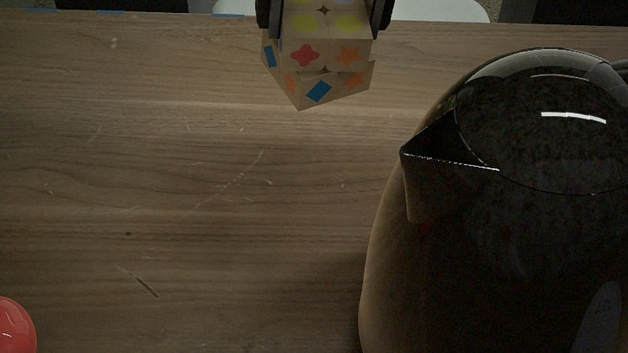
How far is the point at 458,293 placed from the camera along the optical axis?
1.279 feet

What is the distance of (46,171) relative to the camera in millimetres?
608

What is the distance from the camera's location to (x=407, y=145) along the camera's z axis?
363 mm

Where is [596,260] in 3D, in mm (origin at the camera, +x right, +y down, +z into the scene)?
(123, 37, 364)

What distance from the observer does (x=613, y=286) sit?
0.376 meters

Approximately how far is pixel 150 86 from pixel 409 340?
0.332m

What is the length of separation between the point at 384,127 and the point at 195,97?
5.95 inches

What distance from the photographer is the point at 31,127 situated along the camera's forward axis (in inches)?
25.00

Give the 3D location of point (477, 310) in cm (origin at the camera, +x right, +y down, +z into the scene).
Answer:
(7.7, 6.2, 38.9)

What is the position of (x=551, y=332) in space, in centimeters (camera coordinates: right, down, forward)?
(11.0, 7.2, 38.7)

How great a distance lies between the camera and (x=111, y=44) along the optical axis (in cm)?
69.6

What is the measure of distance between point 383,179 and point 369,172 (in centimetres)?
1.2

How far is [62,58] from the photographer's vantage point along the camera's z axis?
684 millimetres

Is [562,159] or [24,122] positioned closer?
[562,159]

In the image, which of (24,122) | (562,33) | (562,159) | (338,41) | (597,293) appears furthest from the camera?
(562,33)

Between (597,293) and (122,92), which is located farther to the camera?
(122,92)

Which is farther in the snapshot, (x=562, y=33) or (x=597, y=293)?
(x=562, y=33)

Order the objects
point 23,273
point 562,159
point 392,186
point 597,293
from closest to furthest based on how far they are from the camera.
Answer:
point 562,159
point 597,293
point 392,186
point 23,273

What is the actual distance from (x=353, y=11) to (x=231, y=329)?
0.212 m

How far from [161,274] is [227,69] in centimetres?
20.0

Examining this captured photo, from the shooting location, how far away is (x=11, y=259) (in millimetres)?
559

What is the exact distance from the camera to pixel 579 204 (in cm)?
35.1

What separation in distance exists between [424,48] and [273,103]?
0.460ft
